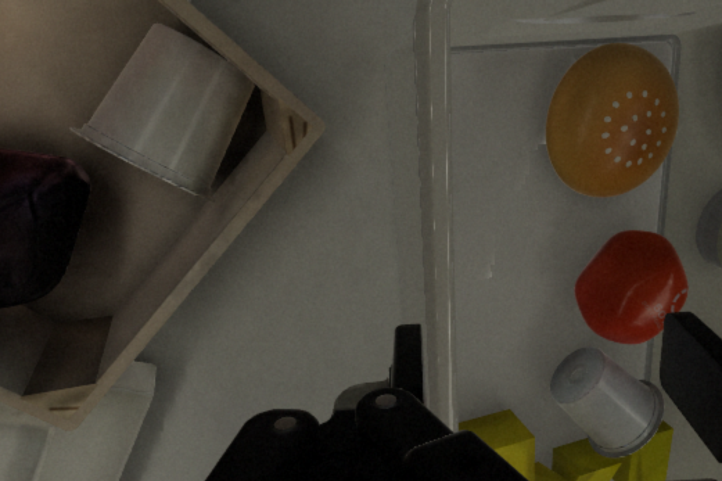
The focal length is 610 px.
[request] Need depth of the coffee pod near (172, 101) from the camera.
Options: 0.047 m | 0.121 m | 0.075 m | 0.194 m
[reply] 0.194 m
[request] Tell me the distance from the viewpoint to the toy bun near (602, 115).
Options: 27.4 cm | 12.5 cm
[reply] 27.4 cm
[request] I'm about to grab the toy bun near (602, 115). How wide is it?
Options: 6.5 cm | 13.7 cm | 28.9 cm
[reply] 6.5 cm
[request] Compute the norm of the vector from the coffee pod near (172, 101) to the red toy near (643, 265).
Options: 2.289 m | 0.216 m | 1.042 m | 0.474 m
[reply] 0.216 m
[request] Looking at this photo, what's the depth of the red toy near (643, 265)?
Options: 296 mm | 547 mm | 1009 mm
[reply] 296 mm
